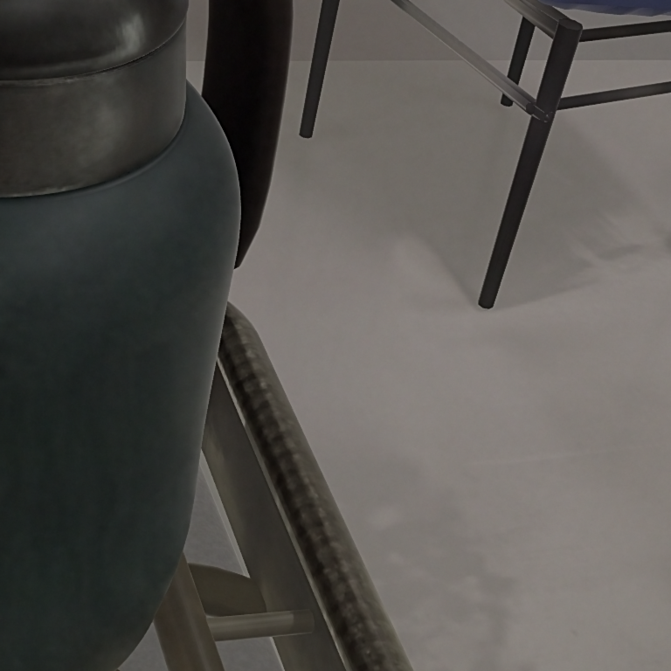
The point at (10, 169) is it farther from camera than the point at (116, 631)? -> no
Distance from the point at (89, 173) to the point at (116, 631)? -> Looks like 5.6 inches.
Say how far the point at (123, 166) is from the point at (121, 512). -> It's about 3.7 inches.
How far away from the viewer does the point at (123, 166) sit? -> I'd estimate 13.3 inches.
For this image, determine the depth of the point at (76, 581). -> Maybe 15.1 inches.
Work out how far the point at (89, 173) is from the camera's viewpoint. -> It's roughly 13.0 inches from the lens.
